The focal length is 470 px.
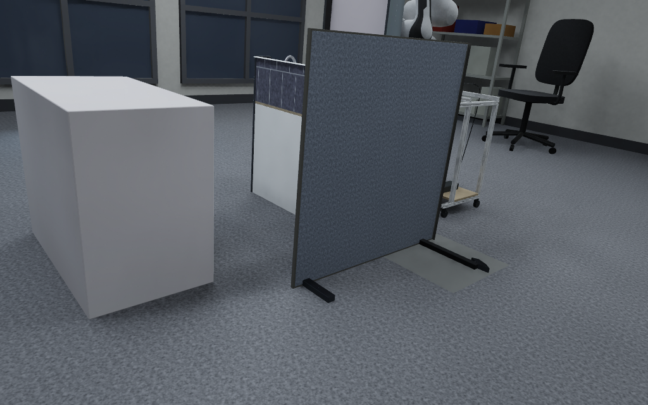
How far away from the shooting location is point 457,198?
2418 mm

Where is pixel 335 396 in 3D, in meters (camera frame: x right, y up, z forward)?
(0.029, -0.474, 1.149)

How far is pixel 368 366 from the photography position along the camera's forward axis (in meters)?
1.265

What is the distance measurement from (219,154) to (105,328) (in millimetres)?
1975

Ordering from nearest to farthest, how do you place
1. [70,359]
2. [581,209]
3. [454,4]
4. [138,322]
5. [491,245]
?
[70,359]
[138,322]
[454,4]
[491,245]
[581,209]

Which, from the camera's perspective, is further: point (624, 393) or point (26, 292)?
point (26, 292)

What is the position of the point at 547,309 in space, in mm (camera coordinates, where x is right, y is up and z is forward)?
(772, -368, 1621)

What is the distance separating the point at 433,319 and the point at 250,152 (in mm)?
2114

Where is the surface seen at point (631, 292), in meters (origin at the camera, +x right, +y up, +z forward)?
(1.170, -0.343, 1.786)

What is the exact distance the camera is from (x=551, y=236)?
2266mm

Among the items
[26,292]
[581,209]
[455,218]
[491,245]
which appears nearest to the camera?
[26,292]

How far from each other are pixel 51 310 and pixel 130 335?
282 millimetres

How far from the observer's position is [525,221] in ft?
7.995

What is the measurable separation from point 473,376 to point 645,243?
1.571 meters

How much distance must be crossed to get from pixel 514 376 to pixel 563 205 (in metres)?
1.774

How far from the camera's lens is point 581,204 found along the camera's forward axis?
279.5 cm

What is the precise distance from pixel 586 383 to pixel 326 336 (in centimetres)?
71.9

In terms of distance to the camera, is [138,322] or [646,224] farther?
[646,224]

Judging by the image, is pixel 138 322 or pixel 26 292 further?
pixel 26 292

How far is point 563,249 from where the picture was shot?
83.90 inches

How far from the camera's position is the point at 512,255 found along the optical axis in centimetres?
201.4

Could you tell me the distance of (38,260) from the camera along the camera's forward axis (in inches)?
64.98

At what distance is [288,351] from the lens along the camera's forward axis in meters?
1.295
